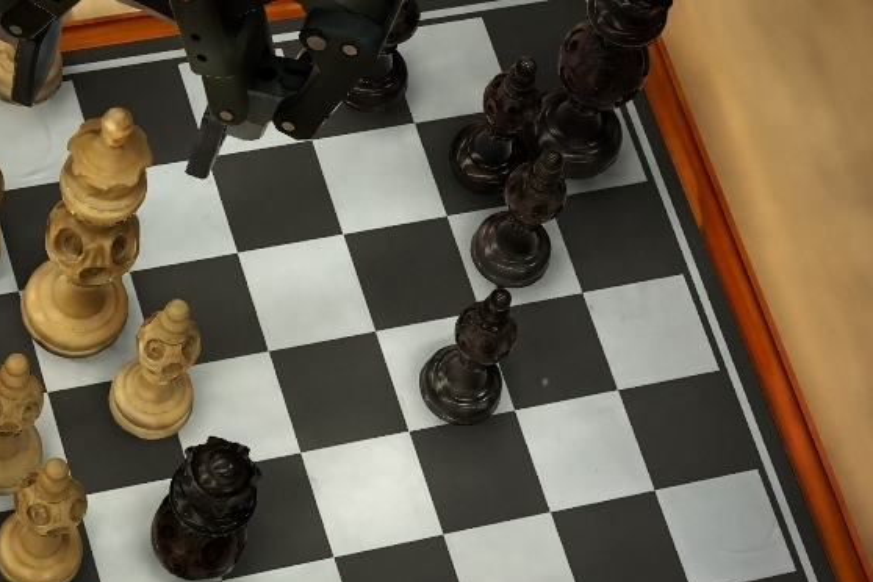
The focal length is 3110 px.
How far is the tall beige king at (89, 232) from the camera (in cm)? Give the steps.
Physical size: about 3.1 cm
Edge pixels: (47, 219), (139, 247)
Apparent size = sqrt((139 - 47)^2 + (247 - 219)^2) = 96 px
Distance from the camera = focal length * physical size / apparent size = 3110 * 3.1 / 96 = 100.4 cm
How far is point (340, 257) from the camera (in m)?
1.09
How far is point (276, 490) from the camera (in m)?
1.04
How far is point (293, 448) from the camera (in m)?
1.05
